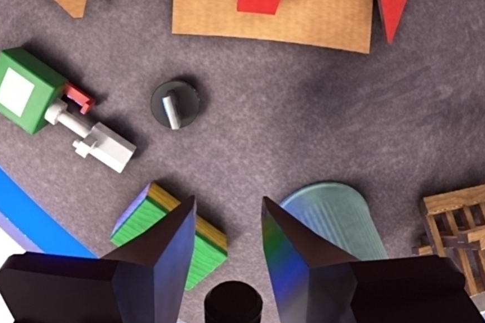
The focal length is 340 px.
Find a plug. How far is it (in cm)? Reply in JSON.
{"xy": [167, 105], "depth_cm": 18.1}
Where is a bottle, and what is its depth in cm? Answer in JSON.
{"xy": [34, 90], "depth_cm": 17.9}
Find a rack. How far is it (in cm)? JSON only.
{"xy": [459, 200], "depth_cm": 23.4}
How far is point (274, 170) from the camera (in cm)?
23.4
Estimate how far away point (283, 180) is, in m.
0.238
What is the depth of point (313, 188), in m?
0.234
